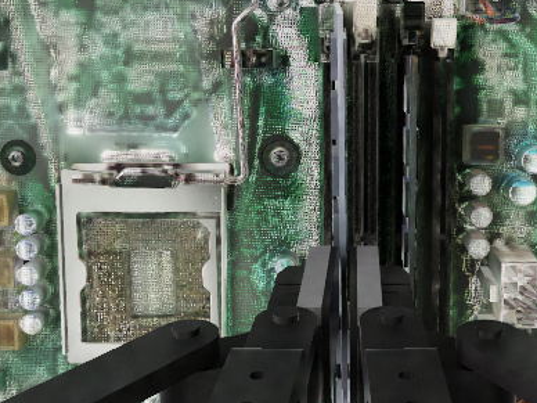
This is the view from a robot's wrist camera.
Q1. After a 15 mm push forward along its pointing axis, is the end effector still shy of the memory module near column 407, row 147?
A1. yep

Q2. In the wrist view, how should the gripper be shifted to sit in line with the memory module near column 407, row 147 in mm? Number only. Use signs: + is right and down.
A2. [16, -27]

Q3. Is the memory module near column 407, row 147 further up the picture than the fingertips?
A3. yep

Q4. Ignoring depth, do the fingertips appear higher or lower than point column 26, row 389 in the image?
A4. higher

